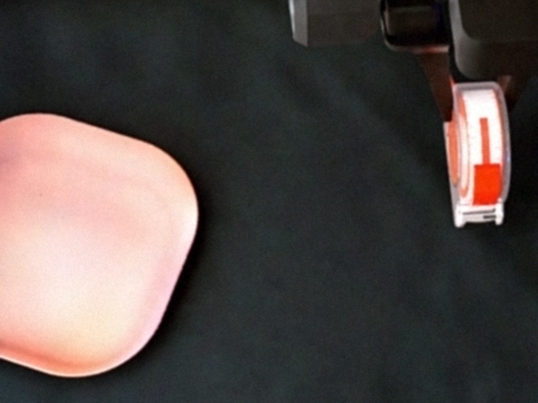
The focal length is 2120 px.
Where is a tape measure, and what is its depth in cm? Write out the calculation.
Pixel: (487, 127)
Edges: (473, 82), (482, 228)
Apparent size = √((482 - 473)² + (228 - 82)²) = 146 px
Actual size ≈ 7.5 cm
Distance from the camera = focal length × actual size / apparent size = 2120 × 7.5 / 146 = 108.9 cm
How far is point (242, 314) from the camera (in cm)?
108.9
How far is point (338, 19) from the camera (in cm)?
96.7
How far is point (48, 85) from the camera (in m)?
1.141
